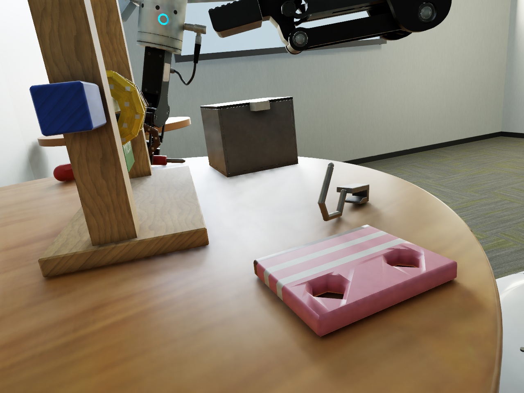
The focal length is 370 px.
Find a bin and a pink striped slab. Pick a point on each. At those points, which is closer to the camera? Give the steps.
Bin: at (265, 125), depth ≈ 40.9 cm
Pink striped slab: at (366, 287), depth ≈ 15.0 cm
Comparison: 15.0 < 40.9
Closer to the camera: pink striped slab
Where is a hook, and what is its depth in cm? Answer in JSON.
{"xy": [362, 191], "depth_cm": 27.7}
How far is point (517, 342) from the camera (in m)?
0.548
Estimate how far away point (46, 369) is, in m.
0.138
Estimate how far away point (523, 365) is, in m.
0.518
